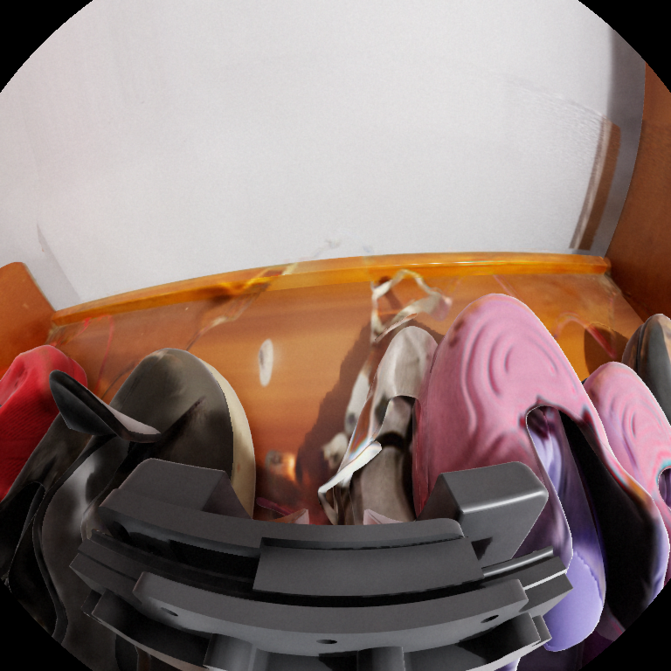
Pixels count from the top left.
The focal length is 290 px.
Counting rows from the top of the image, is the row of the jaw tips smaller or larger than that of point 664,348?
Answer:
The row number is larger for the jaw tips.
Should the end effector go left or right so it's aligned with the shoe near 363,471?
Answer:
I'm going with right.
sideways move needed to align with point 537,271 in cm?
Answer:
Just about 27.3 centimetres to the right.
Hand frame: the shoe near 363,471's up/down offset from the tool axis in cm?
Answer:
I'd say 0.3 centimetres up.
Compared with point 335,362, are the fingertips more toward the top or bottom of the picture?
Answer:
The fingertips are closer to the bottom edge than point 335,362.
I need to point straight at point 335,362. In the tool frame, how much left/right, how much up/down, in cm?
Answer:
It's 0.2 centimetres to the left and 4.4 centimetres up.
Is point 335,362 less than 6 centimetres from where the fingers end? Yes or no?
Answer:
no
